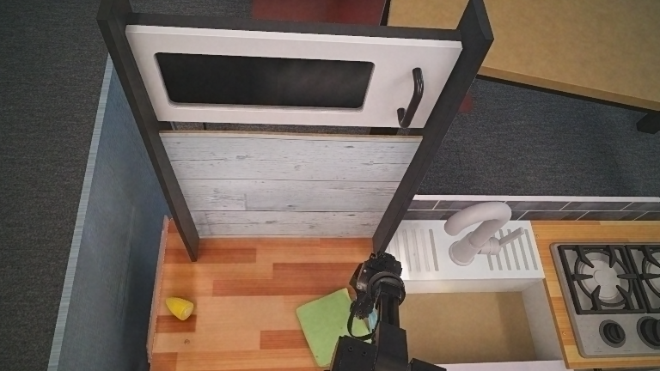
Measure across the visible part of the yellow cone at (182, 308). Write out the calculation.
Real size ≈ 4.3 cm
Opposite edges: (171, 297), (189, 315)
Size in pixels = √((189 − 171)² + (315 − 297)²) = 25 px
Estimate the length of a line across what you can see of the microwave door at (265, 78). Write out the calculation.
Real size ≈ 31.7 cm
Opposite edges: (140, 72), (443, 87)
Size in pixels = √((443 − 140)² + (87 − 72)²) = 303 px
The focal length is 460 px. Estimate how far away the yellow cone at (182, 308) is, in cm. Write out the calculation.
Depth = focal length × real size ÷ size in pixels = 460 × 4.3 ÷ 25 = 79.1 cm
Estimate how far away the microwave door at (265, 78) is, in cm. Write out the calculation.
Depth = focal length × real size ÷ size in pixels = 460 × 31.7 ÷ 303 = 48.1 cm
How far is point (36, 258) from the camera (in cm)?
130.2
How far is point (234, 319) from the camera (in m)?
0.78
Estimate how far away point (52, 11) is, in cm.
173.7
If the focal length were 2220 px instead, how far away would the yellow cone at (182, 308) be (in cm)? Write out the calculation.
Depth = focal length × real size ÷ size in pixels = 2220 × 4.3 ÷ 25 = 381.8 cm
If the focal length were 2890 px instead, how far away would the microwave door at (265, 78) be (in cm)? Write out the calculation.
Depth = focal length × real size ÷ size in pixels = 2890 × 31.7 ÷ 303 = 302.4 cm
